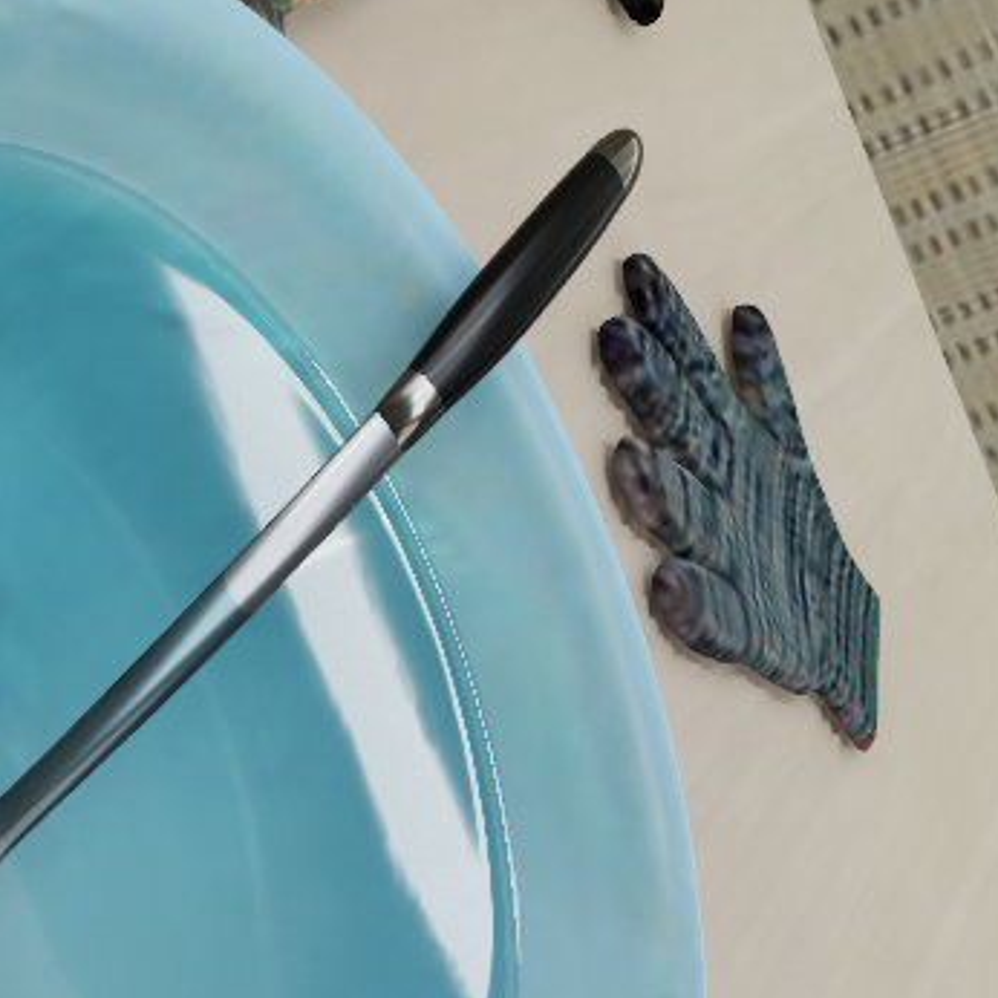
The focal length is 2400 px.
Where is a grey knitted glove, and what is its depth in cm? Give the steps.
Position in the image: (757, 497)
Edges: (630, 256), (804, 694)
Span in pixels = sqrt((804 - 630)^2 + (694 - 256)^2) = 471 px
Actual span: about 14.7 cm
Depth = focal length * actual span / span in pixels = 2400 * 14.7 / 471 = 74.9 cm
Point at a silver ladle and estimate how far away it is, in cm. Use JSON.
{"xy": [543, 258], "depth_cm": 45.8}
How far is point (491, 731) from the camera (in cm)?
47.1
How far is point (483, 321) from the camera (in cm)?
44.6
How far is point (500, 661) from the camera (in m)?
0.471
